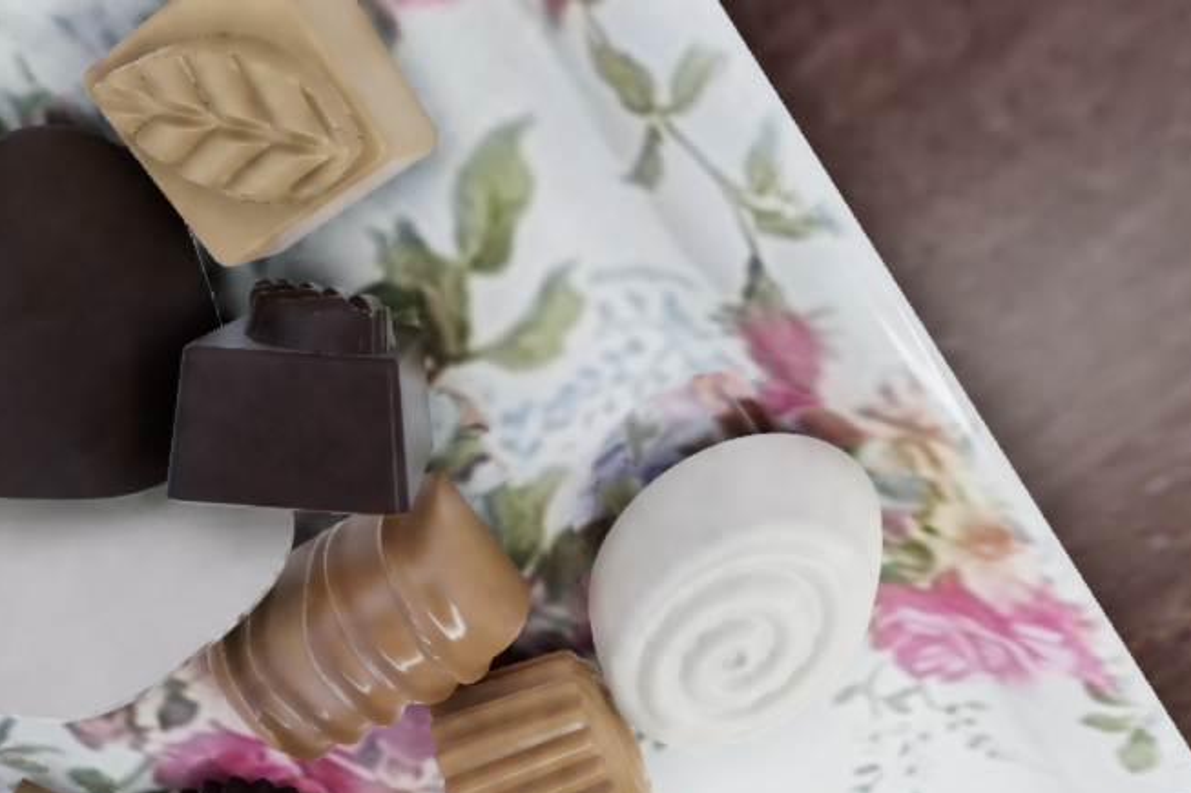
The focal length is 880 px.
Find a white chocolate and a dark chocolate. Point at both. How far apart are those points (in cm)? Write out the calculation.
White chocolate: at (737, 558), depth ≈ 8.5 cm
Dark chocolate: at (334, 400), depth ≈ 7.7 cm
Gap in the image plane ≈ 4.0 cm
Depth gap = 8.5 − 7.7 = 0.8 cm
Distance = √(gap in the image plane² + depth gap²) = √(4.0² + 0.8²) = 4.1 cm
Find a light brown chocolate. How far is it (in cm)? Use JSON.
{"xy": [303, 99], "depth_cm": 6.8}
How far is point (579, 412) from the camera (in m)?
0.098
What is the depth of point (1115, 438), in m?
0.102
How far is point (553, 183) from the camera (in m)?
0.088
